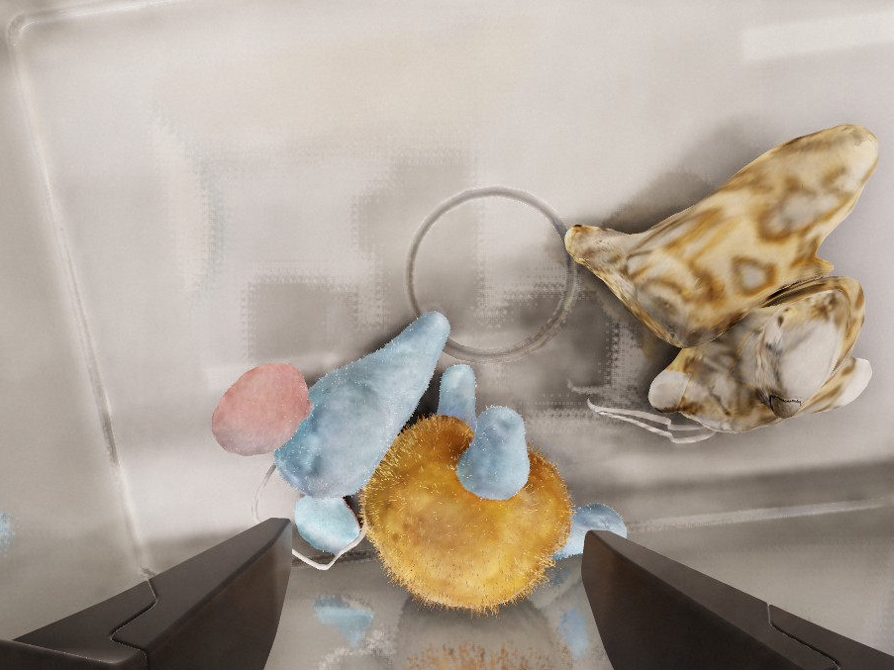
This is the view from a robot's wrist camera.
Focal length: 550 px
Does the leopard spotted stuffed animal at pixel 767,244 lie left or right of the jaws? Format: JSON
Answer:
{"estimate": "right"}
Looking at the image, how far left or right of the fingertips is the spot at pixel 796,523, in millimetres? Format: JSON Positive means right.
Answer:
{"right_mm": 93}
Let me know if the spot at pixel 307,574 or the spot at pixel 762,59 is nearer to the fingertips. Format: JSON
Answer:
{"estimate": "spot at pixel 307,574"}
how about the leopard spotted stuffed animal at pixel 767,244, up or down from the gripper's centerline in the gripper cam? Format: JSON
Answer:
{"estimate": "up"}
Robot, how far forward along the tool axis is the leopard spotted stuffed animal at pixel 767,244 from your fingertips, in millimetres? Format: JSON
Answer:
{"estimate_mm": 11}
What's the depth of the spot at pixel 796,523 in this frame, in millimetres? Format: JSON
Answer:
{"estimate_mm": 138}
